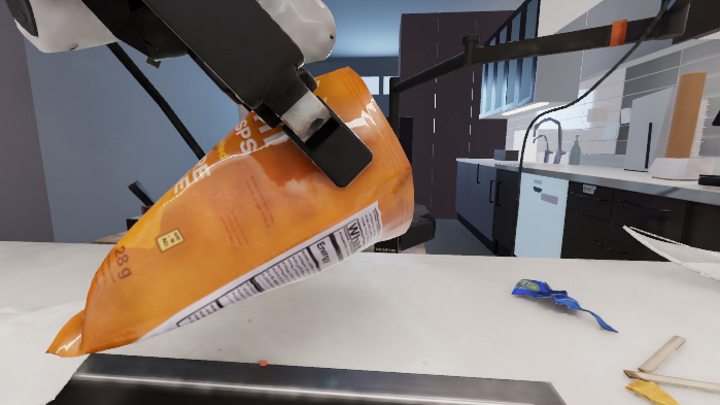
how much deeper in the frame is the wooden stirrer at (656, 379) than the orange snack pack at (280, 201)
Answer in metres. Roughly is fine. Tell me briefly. About 0.03 m.
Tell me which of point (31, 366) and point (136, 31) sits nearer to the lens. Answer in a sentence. Point (136, 31) is nearer the lens.
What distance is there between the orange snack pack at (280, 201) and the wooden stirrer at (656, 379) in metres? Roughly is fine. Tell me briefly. Straight line: 0.22 m.
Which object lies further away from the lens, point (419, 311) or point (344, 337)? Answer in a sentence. Point (419, 311) is more distant.
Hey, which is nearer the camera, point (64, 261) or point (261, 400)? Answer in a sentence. Point (261, 400) is closer to the camera.
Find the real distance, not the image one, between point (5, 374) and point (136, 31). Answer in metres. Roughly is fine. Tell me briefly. Around 0.20 m.
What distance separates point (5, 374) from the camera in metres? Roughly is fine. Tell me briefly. Approximately 0.17 m.
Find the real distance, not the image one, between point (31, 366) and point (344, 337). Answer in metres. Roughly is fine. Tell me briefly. ~0.18 m
